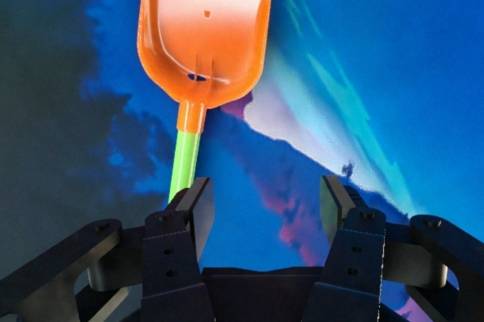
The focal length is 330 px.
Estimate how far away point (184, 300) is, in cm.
6.0
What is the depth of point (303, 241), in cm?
32.9
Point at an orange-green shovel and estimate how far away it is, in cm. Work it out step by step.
Position in the image: (200, 15)
Edges: (144, 70), (256, 83)
Span in the image = sqrt((256 - 144)**2 + (83 - 70)**2) = 113 px
Actual span ~ 9.1 cm
Depth = focal length * actual span / span in the image = 330 * 9.1 / 113 = 26.6 cm
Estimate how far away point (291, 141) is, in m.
0.304
